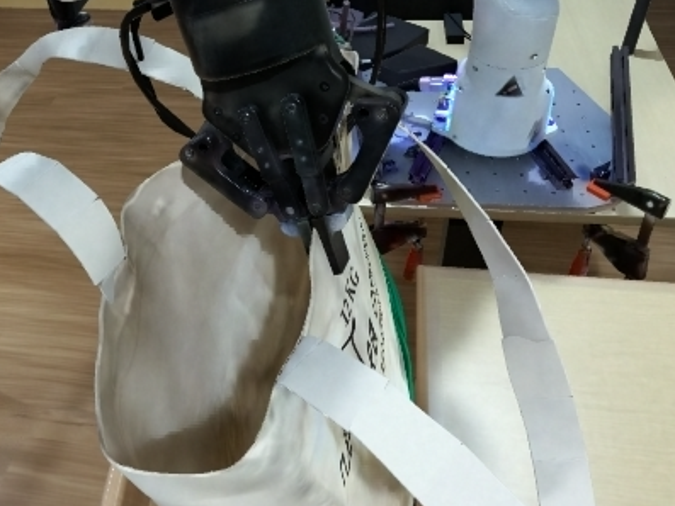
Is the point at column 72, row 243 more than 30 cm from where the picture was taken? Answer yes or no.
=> Yes.
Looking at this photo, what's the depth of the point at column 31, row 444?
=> About 166.2 cm.
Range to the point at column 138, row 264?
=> About 42.4 cm.
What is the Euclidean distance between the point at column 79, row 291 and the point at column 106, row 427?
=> About 181.0 cm.
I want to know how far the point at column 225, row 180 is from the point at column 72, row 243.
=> About 8.9 cm.
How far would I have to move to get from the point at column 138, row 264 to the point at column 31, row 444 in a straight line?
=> About 145.9 cm.
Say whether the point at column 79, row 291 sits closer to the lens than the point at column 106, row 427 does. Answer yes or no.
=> No.
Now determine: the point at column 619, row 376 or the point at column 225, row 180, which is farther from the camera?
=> The point at column 619, row 376.
